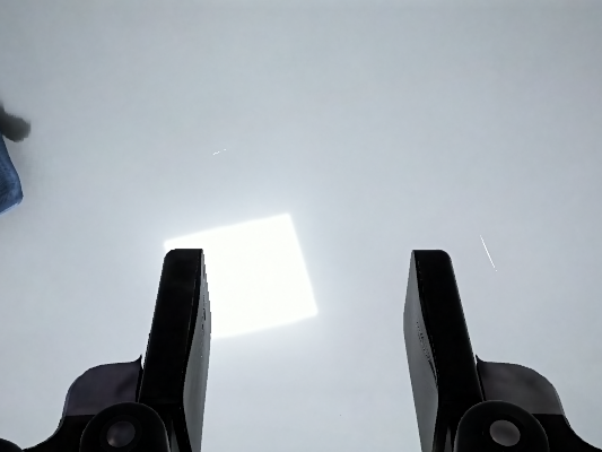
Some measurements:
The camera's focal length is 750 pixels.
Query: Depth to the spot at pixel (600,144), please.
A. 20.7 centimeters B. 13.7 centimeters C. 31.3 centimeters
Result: C
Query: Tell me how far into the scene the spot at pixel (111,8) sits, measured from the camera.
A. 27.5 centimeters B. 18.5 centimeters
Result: A
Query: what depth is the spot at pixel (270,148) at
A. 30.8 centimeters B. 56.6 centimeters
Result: A
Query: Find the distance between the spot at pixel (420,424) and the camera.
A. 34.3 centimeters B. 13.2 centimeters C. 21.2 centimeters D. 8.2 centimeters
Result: B
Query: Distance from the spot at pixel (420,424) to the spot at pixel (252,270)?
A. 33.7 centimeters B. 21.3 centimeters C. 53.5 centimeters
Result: B
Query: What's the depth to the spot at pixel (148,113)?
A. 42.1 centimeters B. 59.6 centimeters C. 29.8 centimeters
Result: C
